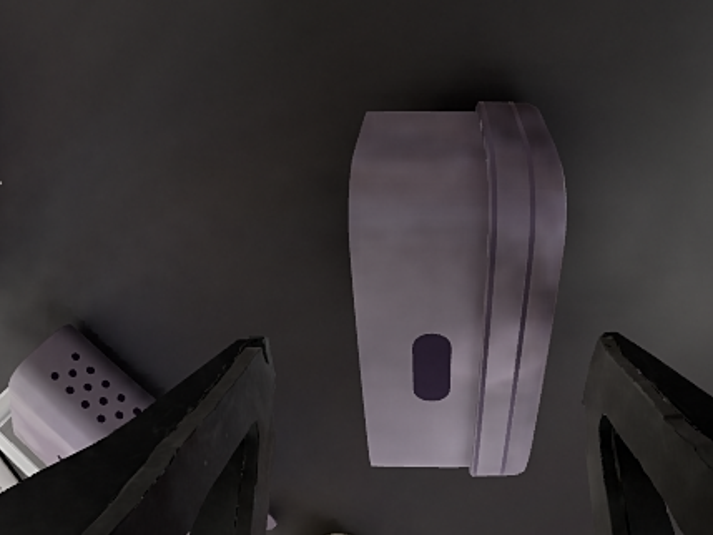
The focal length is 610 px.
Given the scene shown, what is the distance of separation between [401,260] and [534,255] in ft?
0.064

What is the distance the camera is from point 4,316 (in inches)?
11.47

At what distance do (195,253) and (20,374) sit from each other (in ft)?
0.343

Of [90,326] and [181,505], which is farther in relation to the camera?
[90,326]

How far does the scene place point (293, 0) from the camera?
0.126 meters

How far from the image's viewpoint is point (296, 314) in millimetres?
180

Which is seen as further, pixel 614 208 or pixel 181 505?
pixel 614 208

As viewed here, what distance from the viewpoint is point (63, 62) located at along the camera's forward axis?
169 millimetres

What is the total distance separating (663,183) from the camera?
0.111 metres

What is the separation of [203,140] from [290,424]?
0.351 feet

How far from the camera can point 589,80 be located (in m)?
0.107

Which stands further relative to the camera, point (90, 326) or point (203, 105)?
point (90, 326)

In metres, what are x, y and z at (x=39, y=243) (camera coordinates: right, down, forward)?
(-0.132, -0.008, 0.231)

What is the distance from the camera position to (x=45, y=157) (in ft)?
0.650

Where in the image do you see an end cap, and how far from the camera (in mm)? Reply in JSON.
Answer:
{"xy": [457, 278], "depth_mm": 91}

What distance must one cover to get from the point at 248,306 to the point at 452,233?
0.112m

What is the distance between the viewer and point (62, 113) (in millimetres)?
182

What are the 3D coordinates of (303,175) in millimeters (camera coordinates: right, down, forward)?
(-13, -23, 150)
